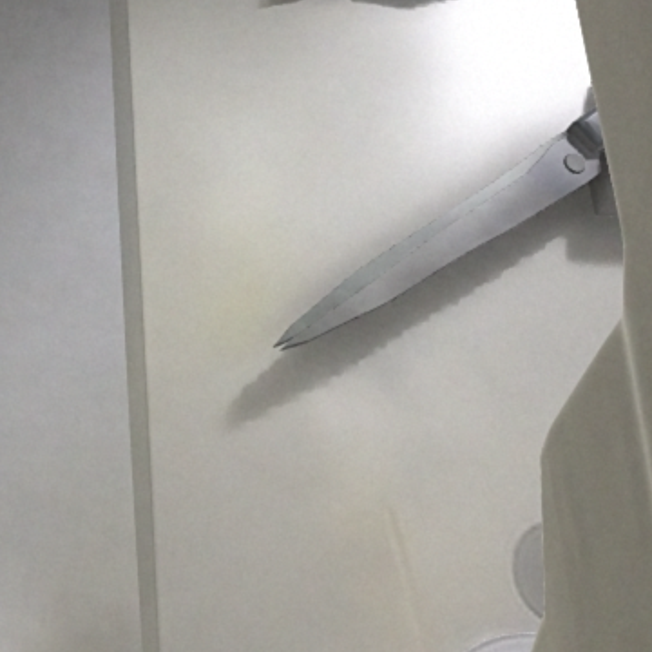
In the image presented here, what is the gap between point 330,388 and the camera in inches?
13.74

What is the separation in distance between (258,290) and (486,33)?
11.5 cm

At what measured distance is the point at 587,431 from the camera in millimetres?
223

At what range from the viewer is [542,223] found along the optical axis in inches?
15.27

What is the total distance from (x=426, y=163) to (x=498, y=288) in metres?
0.04

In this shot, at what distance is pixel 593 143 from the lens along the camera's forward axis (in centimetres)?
38.5

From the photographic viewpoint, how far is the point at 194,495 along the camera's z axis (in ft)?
1.08

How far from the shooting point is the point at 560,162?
383mm

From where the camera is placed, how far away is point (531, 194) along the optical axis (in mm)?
375

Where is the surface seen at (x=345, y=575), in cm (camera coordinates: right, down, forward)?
(0.4, 5.8, 33.1)

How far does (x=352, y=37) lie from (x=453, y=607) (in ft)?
0.53

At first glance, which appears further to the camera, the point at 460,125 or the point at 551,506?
the point at 460,125

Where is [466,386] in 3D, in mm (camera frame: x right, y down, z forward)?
(36, 15, 360)

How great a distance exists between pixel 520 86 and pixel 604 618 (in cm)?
22.1

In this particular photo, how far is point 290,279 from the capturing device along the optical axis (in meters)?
0.36
